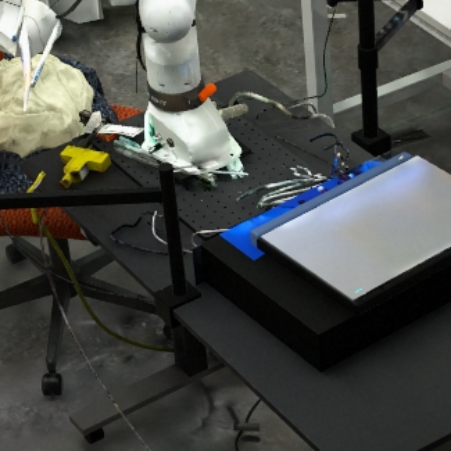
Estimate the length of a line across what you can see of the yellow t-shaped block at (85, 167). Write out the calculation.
Actual size ≈ 9.2 cm
Opposite edges: (64, 167), (108, 167)
Size in the image = 108 - 64 = 44 px
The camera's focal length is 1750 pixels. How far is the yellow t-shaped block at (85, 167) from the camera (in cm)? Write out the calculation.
Depth = focal length × actual size / size in the image = 1750 × 9.2 / 44 = 365.9 cm
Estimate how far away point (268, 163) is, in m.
3.62
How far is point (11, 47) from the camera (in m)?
3.25
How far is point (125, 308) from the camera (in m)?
4.51
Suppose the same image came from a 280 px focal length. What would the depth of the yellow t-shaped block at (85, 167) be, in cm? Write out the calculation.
Depth = focal length × actual size / size in the image = 280 × 9.2 / 44 = 58.5 cm
